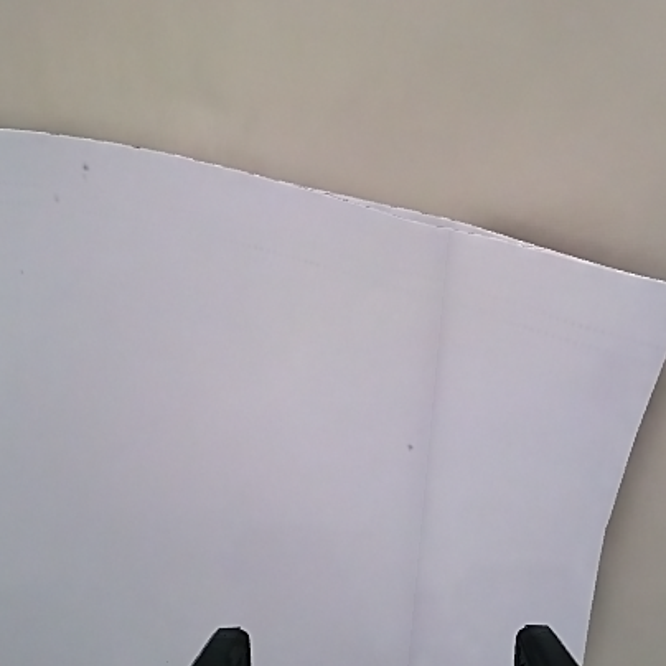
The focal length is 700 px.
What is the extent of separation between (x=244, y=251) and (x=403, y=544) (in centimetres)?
12.5

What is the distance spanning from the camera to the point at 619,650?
261 millimetres

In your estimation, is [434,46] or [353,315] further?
[353,315]

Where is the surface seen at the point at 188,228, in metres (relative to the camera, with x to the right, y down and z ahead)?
(-0.049, -0.036, 0.240)

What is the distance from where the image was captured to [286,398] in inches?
10.02

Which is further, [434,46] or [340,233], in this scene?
[340,233]

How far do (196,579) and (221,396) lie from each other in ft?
0.283

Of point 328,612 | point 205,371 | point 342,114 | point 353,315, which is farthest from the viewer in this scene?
point 328,612

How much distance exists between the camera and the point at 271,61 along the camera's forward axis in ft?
0.709

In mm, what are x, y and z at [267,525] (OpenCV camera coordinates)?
(-25, 75, 276)

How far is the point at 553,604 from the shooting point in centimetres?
23.4

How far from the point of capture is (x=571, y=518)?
221 millimetres

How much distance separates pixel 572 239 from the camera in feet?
0.698

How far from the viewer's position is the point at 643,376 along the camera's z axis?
0.195m

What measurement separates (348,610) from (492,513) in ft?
0.265

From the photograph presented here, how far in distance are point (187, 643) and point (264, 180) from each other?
204 mm

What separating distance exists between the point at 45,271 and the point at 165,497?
0.098 meters

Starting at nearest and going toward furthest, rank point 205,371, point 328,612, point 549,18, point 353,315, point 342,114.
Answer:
point 549,18
point 342,114
point 353,315
point 205,371
point 328,612

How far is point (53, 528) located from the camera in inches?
11.86

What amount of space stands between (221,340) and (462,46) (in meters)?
0.127

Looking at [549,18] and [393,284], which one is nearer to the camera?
[549,18]

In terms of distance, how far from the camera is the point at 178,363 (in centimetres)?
26.0

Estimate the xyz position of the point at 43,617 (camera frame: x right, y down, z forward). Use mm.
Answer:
(-128, 126, 322)
